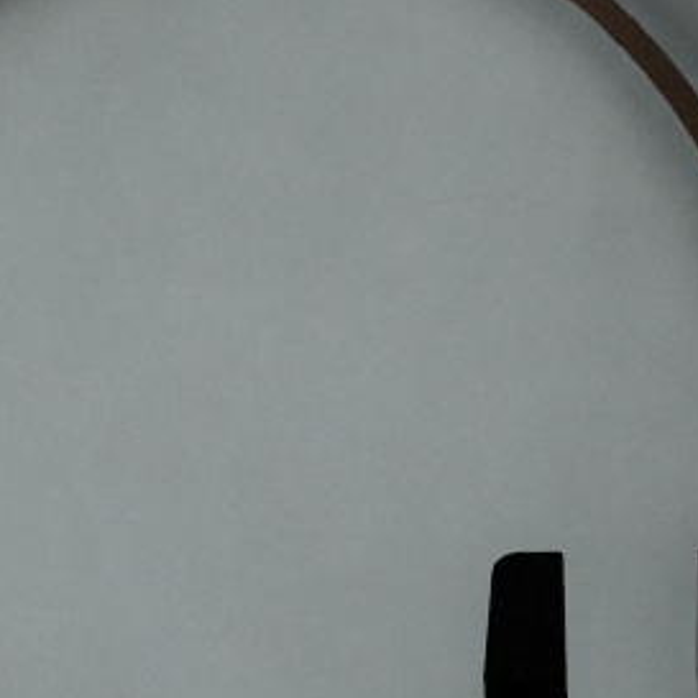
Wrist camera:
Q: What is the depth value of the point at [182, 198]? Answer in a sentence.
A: That's 26.5cm.
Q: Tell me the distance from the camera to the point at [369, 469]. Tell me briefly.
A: Looks like 25.2cm.
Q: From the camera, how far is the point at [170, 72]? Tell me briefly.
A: 26.7cm or so.
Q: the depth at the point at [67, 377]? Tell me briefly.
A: 27.0cm from the camera.
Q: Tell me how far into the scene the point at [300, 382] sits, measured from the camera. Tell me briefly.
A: 25.6cm.
